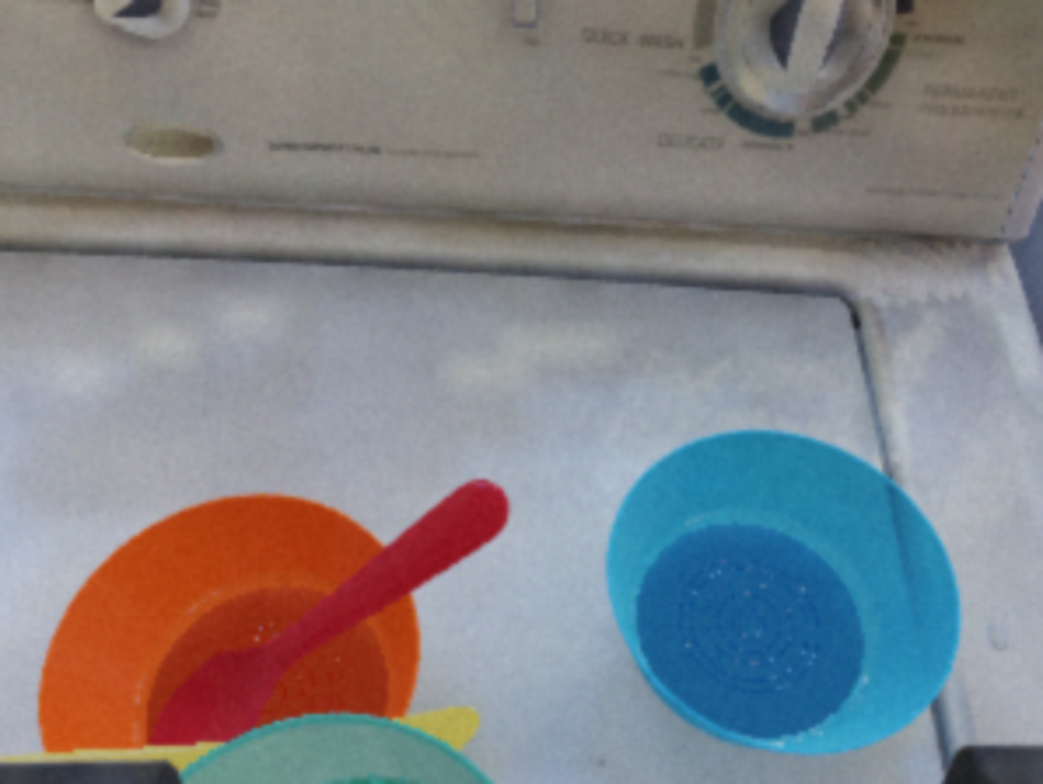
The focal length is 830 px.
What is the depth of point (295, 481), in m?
0.354
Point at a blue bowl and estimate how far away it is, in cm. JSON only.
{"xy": [806, 635], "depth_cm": 32.0}
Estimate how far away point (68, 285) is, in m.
0.405
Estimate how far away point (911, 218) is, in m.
0.400
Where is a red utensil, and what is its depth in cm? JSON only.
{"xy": [215, 705], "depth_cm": 29.6}
